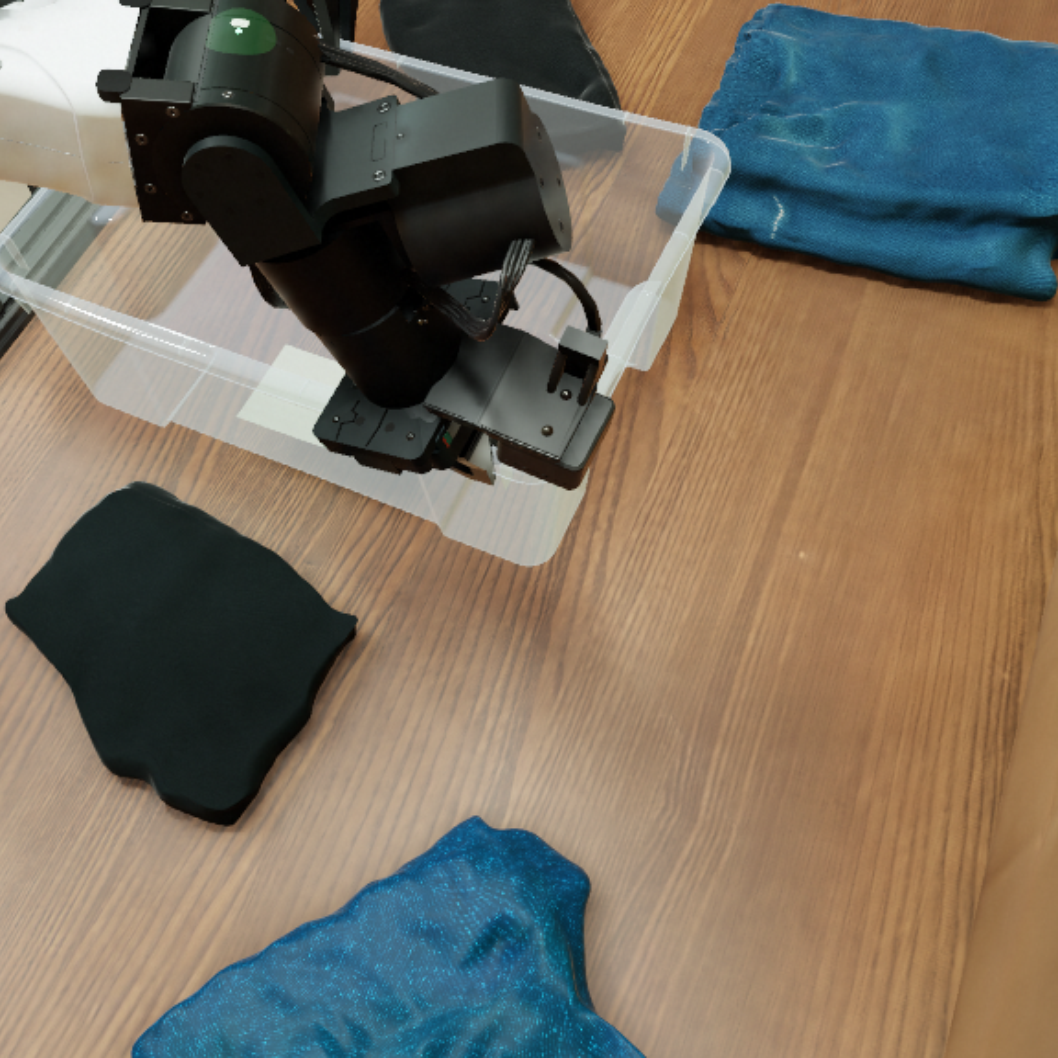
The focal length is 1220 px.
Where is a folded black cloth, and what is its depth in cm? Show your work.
Pixel: (160, 583)
Endpoints: (95, 749), (244, 536)
Size in pixels = √((244 − 95)² + (749 − 536)²) = 260 px
Physical size ≈ 16.0 cm
Depth = focal length × physical size / size in pixels = 1220 × 16.0 / 260 = 75.1 cm
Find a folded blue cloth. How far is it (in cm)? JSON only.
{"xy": [1009, 175], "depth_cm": 84.2}
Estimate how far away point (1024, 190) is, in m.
0.834
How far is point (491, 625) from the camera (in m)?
0.766
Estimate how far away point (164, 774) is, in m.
0.702
